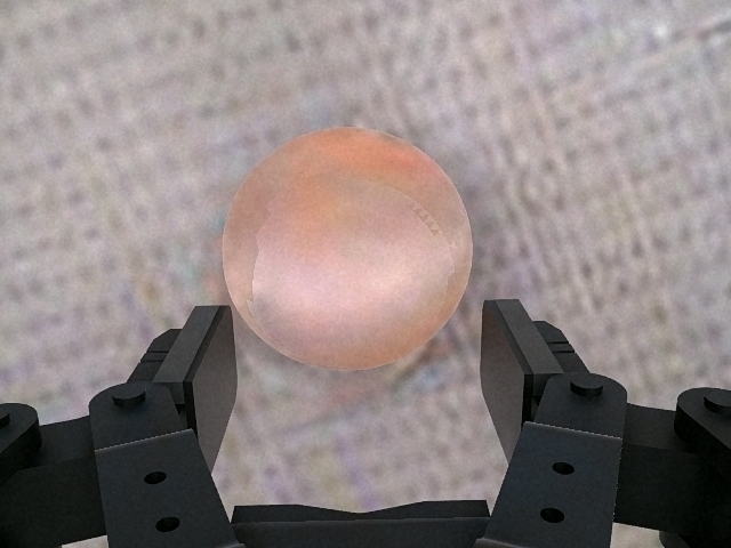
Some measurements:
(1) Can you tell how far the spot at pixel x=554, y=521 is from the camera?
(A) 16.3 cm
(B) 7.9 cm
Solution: (B)
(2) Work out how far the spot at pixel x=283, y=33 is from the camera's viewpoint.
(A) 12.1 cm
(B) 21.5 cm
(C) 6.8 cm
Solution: (B)
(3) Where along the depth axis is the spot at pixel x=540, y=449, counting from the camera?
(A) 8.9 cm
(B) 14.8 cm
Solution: (A)
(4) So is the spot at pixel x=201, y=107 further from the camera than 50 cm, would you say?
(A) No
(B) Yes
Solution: (A)
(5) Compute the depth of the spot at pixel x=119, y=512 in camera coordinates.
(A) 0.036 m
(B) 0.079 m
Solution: (B)
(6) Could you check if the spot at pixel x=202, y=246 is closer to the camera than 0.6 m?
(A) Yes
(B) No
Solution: (A)
